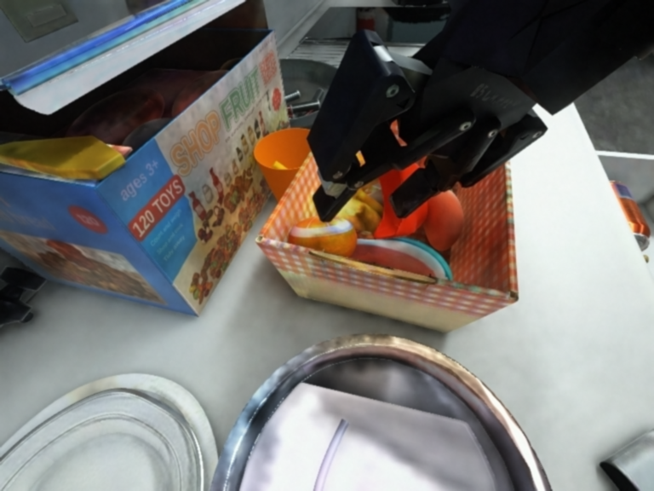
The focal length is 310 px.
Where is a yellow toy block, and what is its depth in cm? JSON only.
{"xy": [38, 155], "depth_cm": 19.1}
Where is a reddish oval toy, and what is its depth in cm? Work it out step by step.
Pixel: (448, 216)
Edge pixels: (424, 227), (463, 214)
Size in pixels = sqrt((463 - 424)^2 + (227 - 214)^2) = 41 px
Actual size ≈ 4.1 cm
Distance from the camera = focal length * actual size / size in pixels = 310 * 4.1 / 41 = 31.0 cm
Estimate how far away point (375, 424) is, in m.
0.086
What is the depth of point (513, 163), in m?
0.417
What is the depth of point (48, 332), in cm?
29.8
